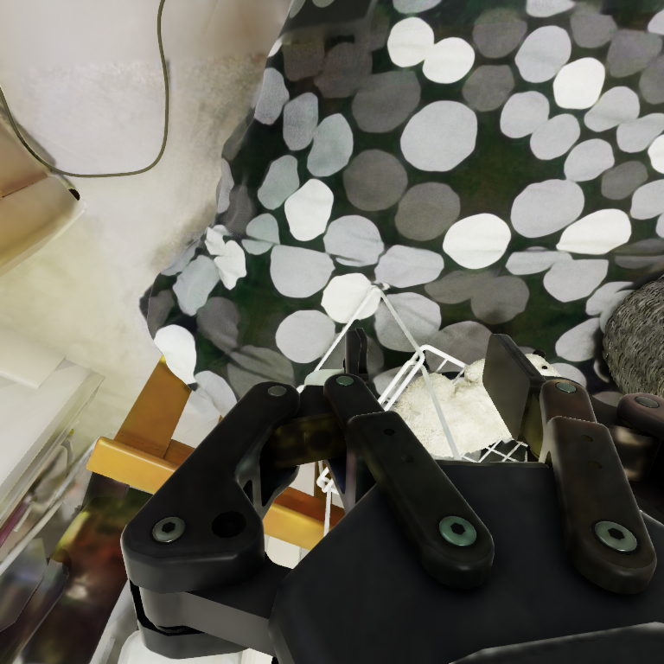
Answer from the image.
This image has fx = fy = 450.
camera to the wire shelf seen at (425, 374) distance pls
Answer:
49.2 centimeters.
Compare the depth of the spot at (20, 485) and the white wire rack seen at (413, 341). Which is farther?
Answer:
The spot at (20, 485).
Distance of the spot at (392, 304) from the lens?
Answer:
67.2 centimeters.
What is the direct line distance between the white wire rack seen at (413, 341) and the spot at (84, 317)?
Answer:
142.9 centimeters.
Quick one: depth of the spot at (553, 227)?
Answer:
58.7 centimeters.
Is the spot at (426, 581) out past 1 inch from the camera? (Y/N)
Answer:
Y.
